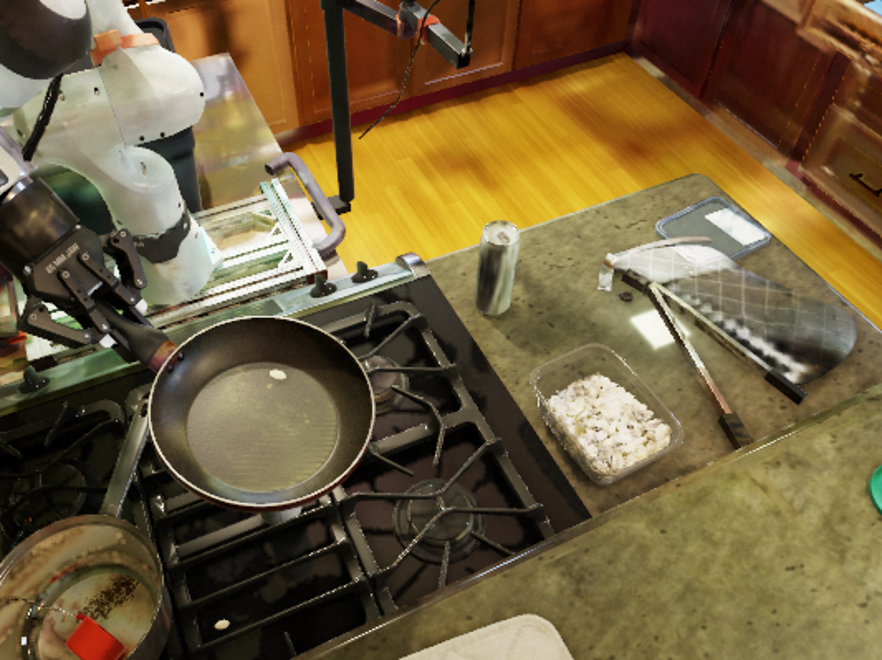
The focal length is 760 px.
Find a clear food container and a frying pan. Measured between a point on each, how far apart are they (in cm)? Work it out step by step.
Clear food container: pixel (560, 376), depth ≈ 105.3 cm
Frying pan: pixel (330, 419), depth ≈ 72.9 cm
Difference across the image ≈ 29.7 cm
Depth difference = 105.3 - 72.9 = 32.4 cm
Straight-line distance = sqrt(difference across the image^2 + depth difference^2) = sqrt(29.7^2 + 32.4^2) = 44.0 cm
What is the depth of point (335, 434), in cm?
72.0
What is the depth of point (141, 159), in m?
1.12
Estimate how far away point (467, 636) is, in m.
0.69
